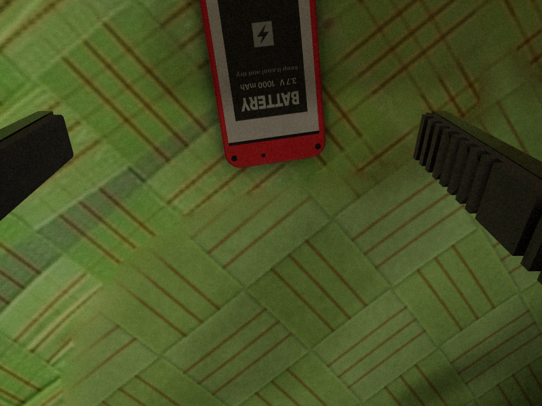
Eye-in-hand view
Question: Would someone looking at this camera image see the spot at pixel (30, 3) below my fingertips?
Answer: no

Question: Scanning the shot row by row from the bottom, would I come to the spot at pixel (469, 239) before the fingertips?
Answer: yes

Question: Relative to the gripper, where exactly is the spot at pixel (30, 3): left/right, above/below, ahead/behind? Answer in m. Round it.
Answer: left 0.09m, then up 0.03m, then forward 0.08m

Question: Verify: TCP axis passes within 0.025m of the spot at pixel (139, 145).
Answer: no

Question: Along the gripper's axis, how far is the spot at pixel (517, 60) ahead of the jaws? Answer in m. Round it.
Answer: approximately 0.09m

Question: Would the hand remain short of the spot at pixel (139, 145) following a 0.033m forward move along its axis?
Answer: yes

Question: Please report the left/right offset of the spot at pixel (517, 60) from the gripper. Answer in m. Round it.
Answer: right 0.13m

